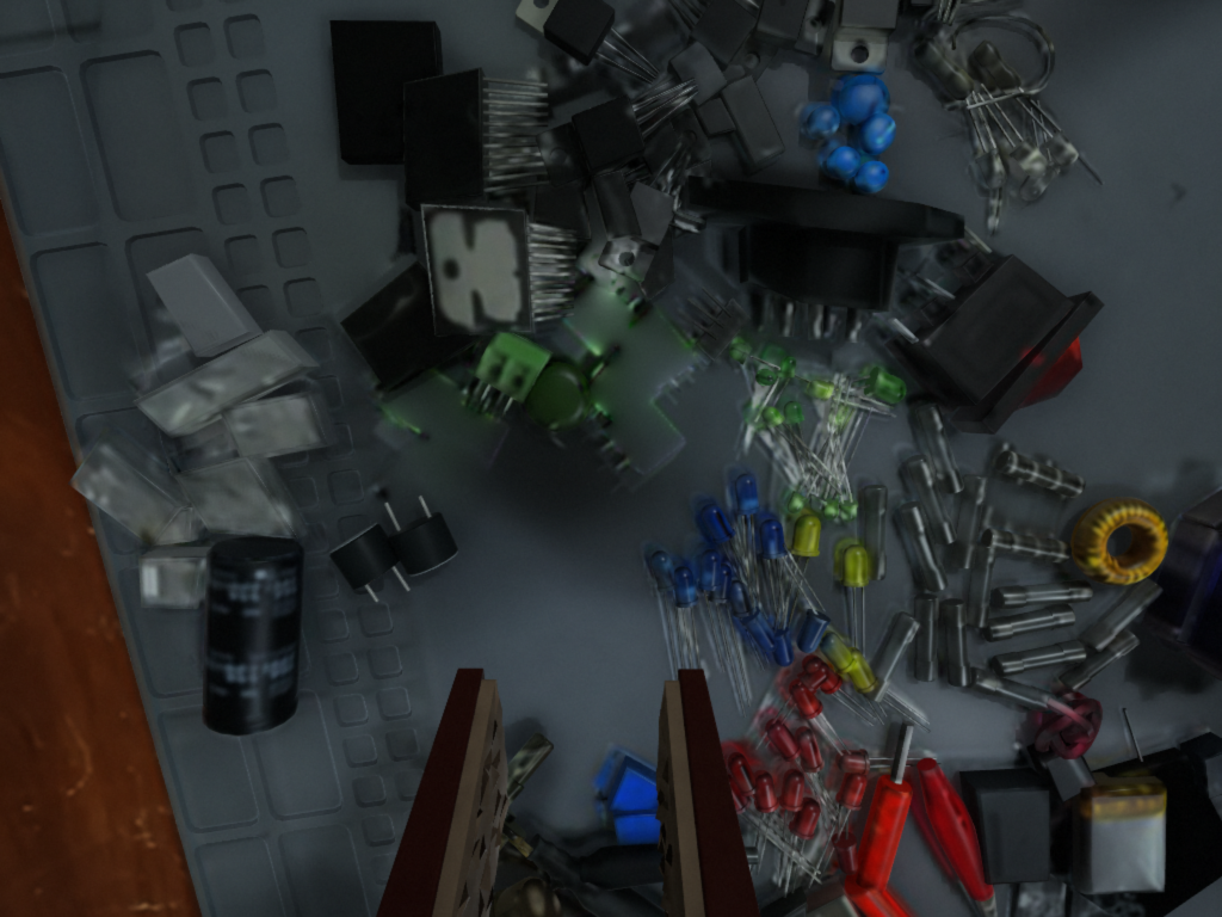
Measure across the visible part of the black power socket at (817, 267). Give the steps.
Physical span ≈ 2.9 cm
Opposite edges: (809, 340), (826, 191)
Apparent span = √((826 − 809)² + (340 − 191)²) = 150 px
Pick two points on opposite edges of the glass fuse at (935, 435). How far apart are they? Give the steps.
Physical span ≈ 2.0 cm
Opposite edges: (925, 404), (954, 492)
Apparent span = √((954 − 925)² + (492 − 404)²) = 93 px
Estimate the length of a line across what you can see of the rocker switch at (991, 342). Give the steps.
Physical span ≈ 3.4 cm
Opposite edges: (920, 305), (1067, 383)
Apparent span = √((1067 − 920)² + (383 − 305)²) = 166 px
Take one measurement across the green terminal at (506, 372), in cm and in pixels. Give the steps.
Physical span ≈ 1.2 cm
Opposite edges: (480, 358), (532, 387)
Apparent span = √((532 − 480)² + (387 − 358)²) = 60 px
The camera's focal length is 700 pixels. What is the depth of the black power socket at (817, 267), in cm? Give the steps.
Distance = focal length × physical span / apparent span = 700 × 2.9 / 150 = 13.5 cm
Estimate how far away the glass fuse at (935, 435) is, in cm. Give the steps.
Distance = focal length × physical span / apparent span = 700 × 2.0 / 93 = 15.1 cm
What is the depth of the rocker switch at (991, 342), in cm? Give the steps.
Distance = focal length × physical span / apparent span = 700 × 3.4 / 166 = 14.3 cm
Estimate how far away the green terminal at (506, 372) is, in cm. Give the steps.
Distance = focal length × physical span / apparent span = 700 × 1.2 / 60 = 14.0 cm
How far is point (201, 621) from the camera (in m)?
0.160
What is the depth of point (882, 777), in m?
0.165
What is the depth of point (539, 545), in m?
0.158
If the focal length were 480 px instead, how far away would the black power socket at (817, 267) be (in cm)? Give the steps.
Distance = focal length × physical span / apparent span = 480 × 2.9 / 150 = 9.3 cm
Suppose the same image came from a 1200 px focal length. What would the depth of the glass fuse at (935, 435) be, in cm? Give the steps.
Distance = focal length × physical span / apparent span = 1200 × 2.0 / 93 = 25.8 cm
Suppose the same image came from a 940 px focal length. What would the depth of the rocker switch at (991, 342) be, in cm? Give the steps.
Distance = focal length × physical span / apparent span = 940 × 3.4 / 166 = 19.3 cm
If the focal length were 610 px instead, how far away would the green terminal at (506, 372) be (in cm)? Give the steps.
Distance = focal length × physical span / apparent span = 610 × 1.2 / 60 = 12.2 cm
